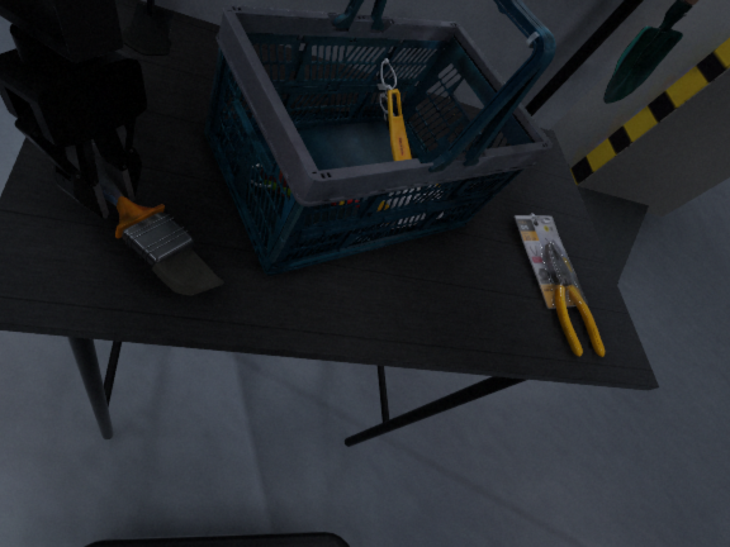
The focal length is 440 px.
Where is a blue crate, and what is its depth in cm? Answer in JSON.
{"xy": [295, 226], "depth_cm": 38.0}
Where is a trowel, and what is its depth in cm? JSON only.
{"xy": [636, 57], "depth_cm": 51.7}
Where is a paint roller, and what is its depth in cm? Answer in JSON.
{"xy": [399, 143], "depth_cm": 51.5}
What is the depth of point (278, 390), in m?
1.271
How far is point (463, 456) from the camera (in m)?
1.372
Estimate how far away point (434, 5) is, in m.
0.589
